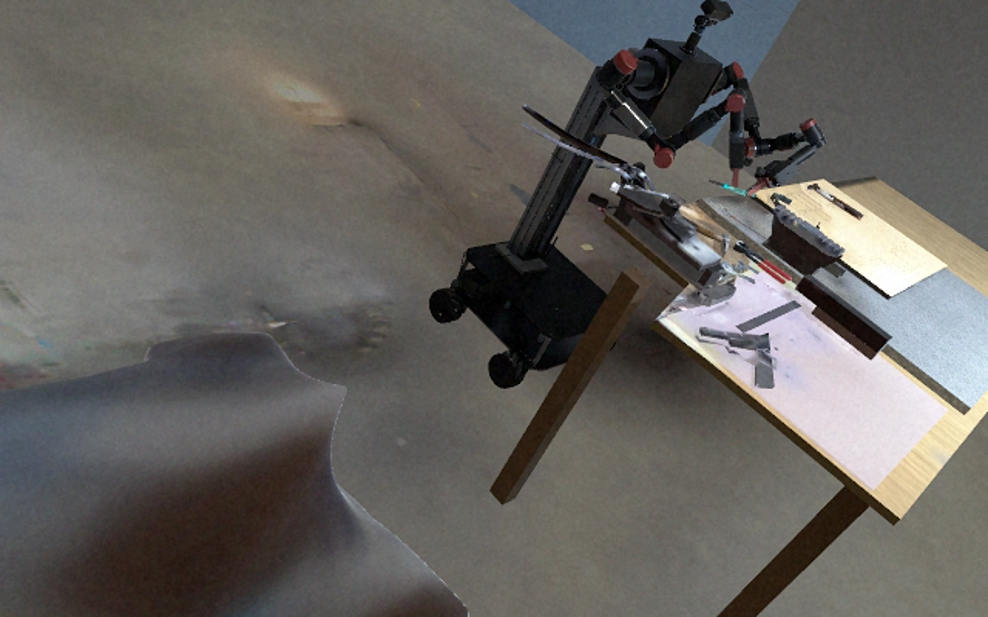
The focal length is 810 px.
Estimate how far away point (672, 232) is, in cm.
231.2
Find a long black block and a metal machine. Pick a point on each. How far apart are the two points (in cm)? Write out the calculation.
Long black block: at (866, 333), depth ≈ 238.0 cm
Metal machine: at (653, 221), depth ≈ 233.7 cm
Offset in the image plane ≈ 71.6 cm
Depth offset = 238.0 - 233.7 = 4.3 cm
Straight-line distance = sqrt(offset in the image plane^2 + depth offset^2) = sqrt(71.6^2 + 4.3^2) = 71.7 cm
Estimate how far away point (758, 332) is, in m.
2.24
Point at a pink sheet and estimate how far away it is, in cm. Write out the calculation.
Pixel: (814, 372)
Edge pixels: (730, 299), (910, 451)
Apparent size = sqrt((910 - 730)^2 + (451 - 299)^2) = 236 px
True size ≈ 60.6 cm
Depth = focal length * true size / apparent size = 810 * 60.6 / 236 = 208.0 cm
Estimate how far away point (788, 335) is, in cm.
230.3
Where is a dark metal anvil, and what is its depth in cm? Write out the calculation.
Pixel: (795, 236)
Edge pixels: (772, 224), (828, 265)
Apparent size = sqrt((828 - 772)^2 + (265 - 224)^2) = 69 px
True size ≈ 22.5 cm
Depth = focal length * true size / apparent size = 810 * 22.5 / 69 = 264.1 cm
